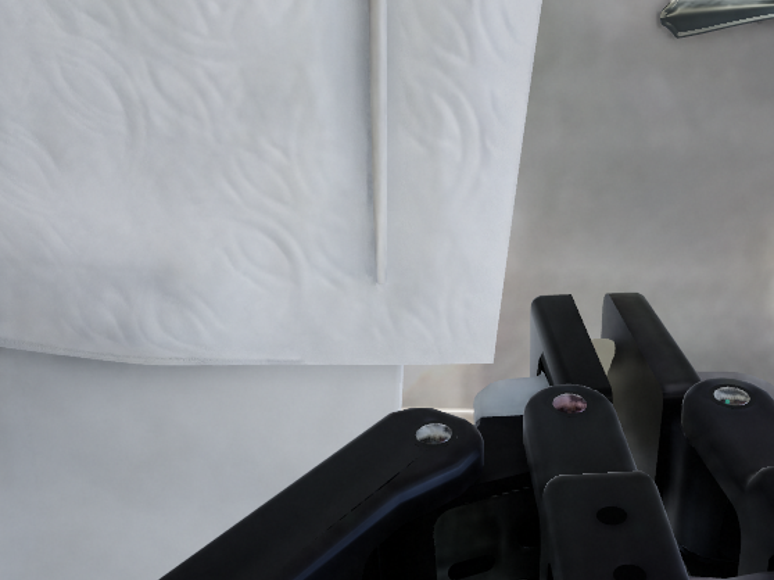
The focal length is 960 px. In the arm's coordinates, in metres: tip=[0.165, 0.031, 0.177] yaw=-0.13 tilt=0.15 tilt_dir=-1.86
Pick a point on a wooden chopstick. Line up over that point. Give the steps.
Wooden chopstick: at (379, 146)
Going straight down, the gripper lands at: (509, 93)
Gap right in the image ≈ -0.040 m
Gap up in the image ≈ -0.015 m
Image right, in the arm's axes = (cos(yaw), sin(yaw)) = (cos(-0.13), sin(-0.13)) = (0.992, -0.130)
Image up, in the arm's axes = (-sin(yaw), cos(yaw)) = (0.130, 0.992)
Move = gap right × image right + gap up × image up = -0.040 × (0.992, -0.130) + (-0.015) × (0.130, 0.992) = (-0.042, -0.010) m
Goal = tip + move = (0.165, 0.031) + (-0.042, -0.010) = (0.123, 0.021) m
Distance to move = √((-0.042)² + (-0.010)²) = 0.043 m
Lined up before the move (within 0.02 m)? 0.043 ≥ 0.02, so no
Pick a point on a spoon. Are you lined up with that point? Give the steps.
Spoon: at (740, 11)
Going straight down, the gripper lands at: (509, 93)
Gap right in the image ≈ 0.127 m
Gap up in the image ≈ -0.021 m (measured in the arm's xy plane; from this camera angle, the point appears above the landing spot)
Image right, in the arm's axes = (cos(yaw), sin(yaw)) = (cos(-0.13), sin(-0.13)) = (0.992, -0.130)
Image up, in the arm's axes = (-sin(yaw), cos(yaw)) = (0.130, 0.992)
Move = gap right × image right + gap up × image up = 0.127 × (0.992, -0.130) + (-0.021) × (0.130, 0.992) = (0.123, -0.037) m
Goal = tip + move = (0.165, 0.031) + (0.123, -0.037) = (0.288, -0.006) m
Distance to move = √(0.123² + (-0.037)²) = 0.128 m
Lined up (within 0.02 m)? 0.128 ≥ 0.02, so no
